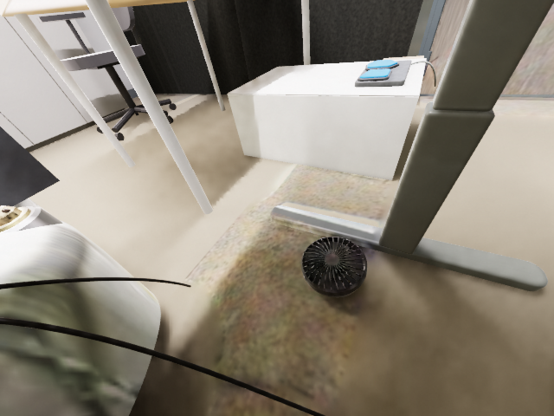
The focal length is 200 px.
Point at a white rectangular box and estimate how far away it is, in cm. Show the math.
Location: (329, 105)
Opposite edges: (231, 91), (411, 122)
Apparent size = sqrt((411 - 231)**2 + (122 - 91)**2) = 183 px
Actual size ~ 68.5 cm
Depth = focal length * actual size / apparent size = 200 * 68.5 / 183 = 74.9 cm
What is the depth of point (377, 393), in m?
0.36
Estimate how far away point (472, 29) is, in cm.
23.4
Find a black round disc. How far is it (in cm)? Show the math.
Location: (336, 262)
Opposite edges: (311, 243), (357, 289)
Apparent size = sqrt((357 - 311)**2 + (289 - 243)**2) = 65 px
Actual size ~ 15.6 cm
Depth = focal length * actual size / apparent size = 200 * 15.6 / 65 = 48.0 cm
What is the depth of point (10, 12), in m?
0.67
